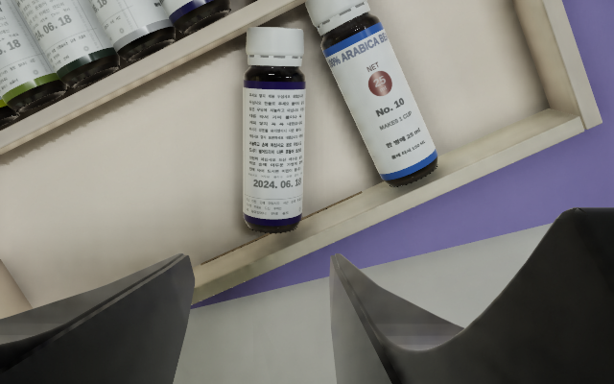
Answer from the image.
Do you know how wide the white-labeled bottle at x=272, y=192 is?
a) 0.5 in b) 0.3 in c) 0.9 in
c) 0.9 in

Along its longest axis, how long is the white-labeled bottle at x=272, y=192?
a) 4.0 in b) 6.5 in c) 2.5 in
c) 2.5 in

